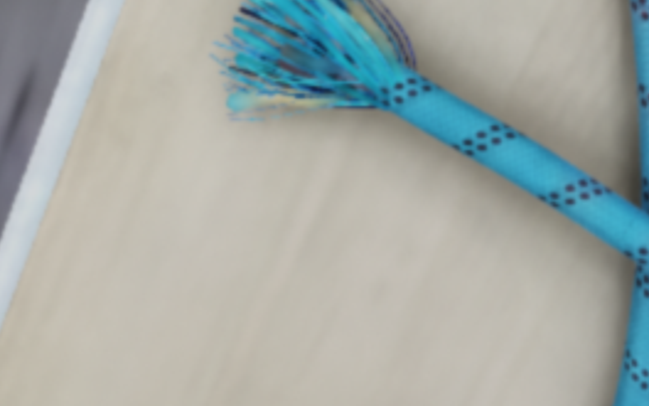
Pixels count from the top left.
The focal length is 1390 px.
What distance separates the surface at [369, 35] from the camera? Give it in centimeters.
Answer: 37.2 cm
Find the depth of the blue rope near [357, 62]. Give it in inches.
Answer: 14.6 in
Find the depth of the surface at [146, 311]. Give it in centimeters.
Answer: 42.5 cm
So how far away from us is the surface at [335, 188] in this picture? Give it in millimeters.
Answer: 402 mm
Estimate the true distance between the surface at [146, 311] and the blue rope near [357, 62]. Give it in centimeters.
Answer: 10.8 cm
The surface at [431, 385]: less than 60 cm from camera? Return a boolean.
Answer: true
